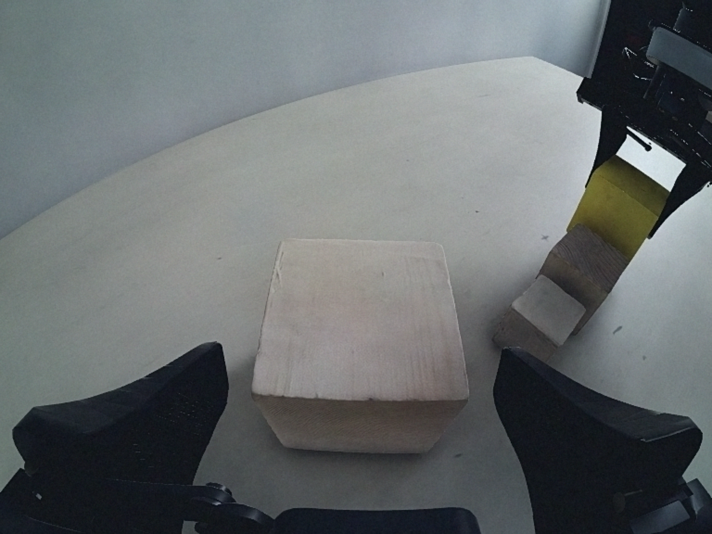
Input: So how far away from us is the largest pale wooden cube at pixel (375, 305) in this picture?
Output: 147 mm
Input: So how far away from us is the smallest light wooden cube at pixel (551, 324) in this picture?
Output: 187 mm
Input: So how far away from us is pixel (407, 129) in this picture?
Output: 422 mm
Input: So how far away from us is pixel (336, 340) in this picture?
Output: 135 mm
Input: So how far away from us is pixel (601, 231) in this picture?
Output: 233 mm
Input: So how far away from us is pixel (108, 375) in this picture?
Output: 198 mm
